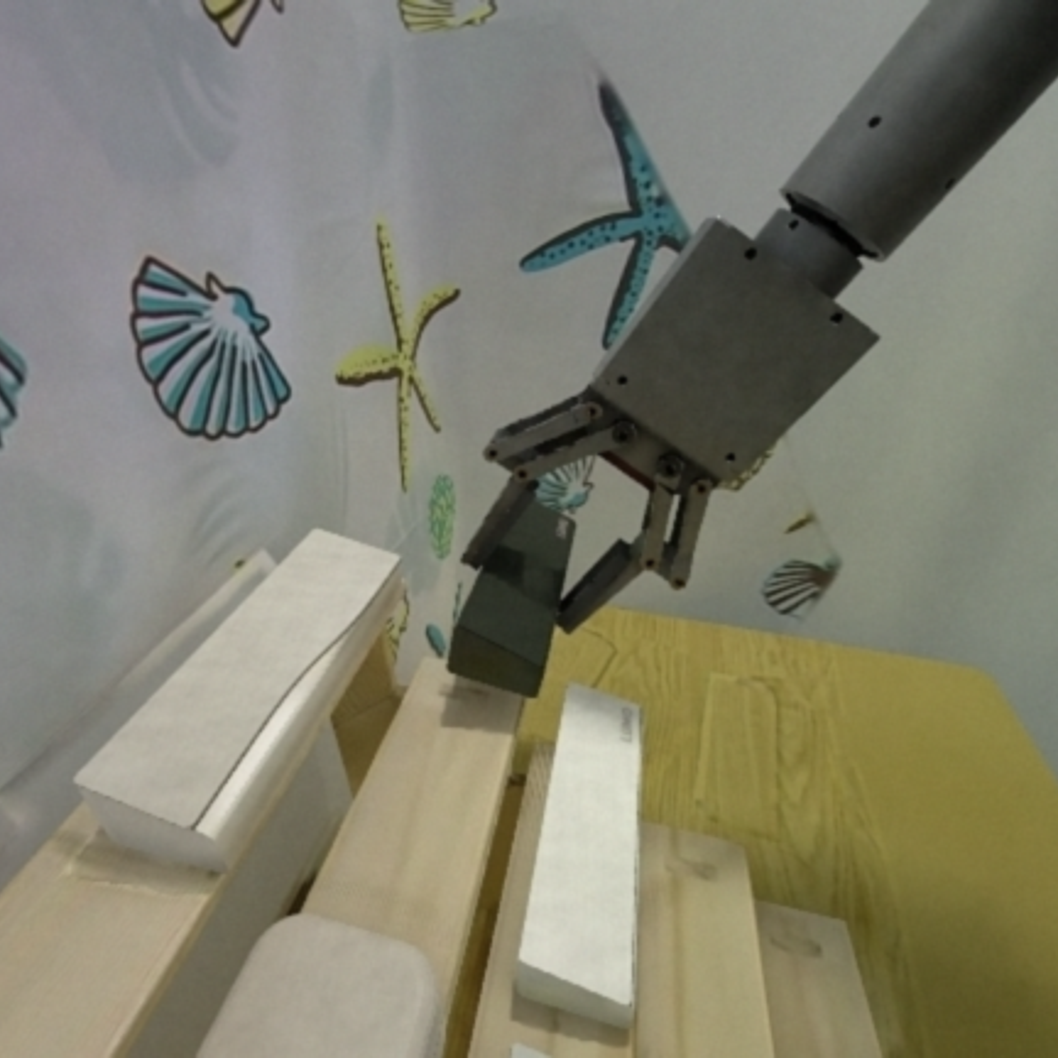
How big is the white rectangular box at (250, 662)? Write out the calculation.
Real span ≈ 15.8 cm
Endpoints: (137, 849), (330, 532)
Apparent span = sqrt((330 - 137)^2 + (849 - 532)^2) = 371 px
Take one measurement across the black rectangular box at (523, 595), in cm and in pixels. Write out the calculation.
Real span ≈ 5.0 cm
Endpoints: (475, 581), (557, 606)
Apparent span = sqrt((557 - 475)^2 + (606 - 581)^2) = 86 px
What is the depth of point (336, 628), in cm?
25.3
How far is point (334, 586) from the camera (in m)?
0.275
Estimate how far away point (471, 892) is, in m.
0.233
